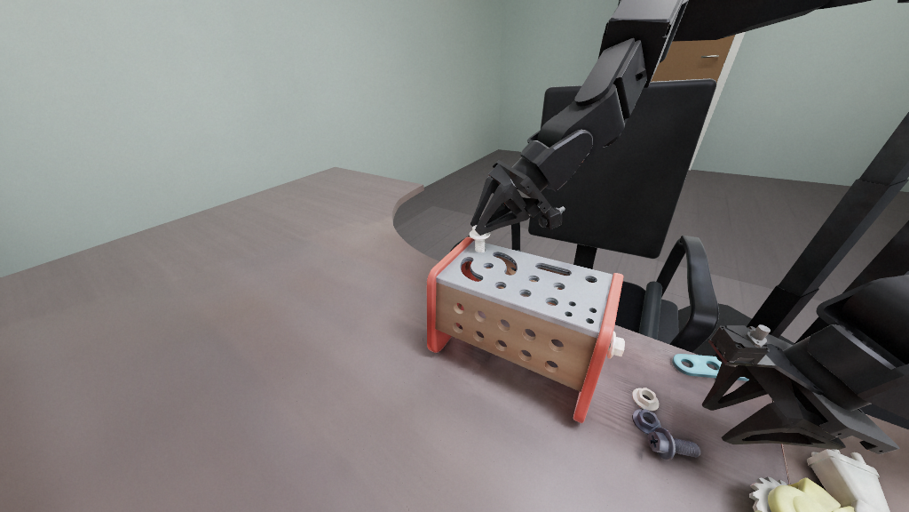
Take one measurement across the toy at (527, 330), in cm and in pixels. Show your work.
True span ≈ 24.2 cm
Endpoints: (427, 306), (607, 350)
Span in pixels = √((607 - 427)² + (350 - 306)²) = 185 px
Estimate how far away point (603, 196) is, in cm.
96.7
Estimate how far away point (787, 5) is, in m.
0.475
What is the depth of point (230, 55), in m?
1.566
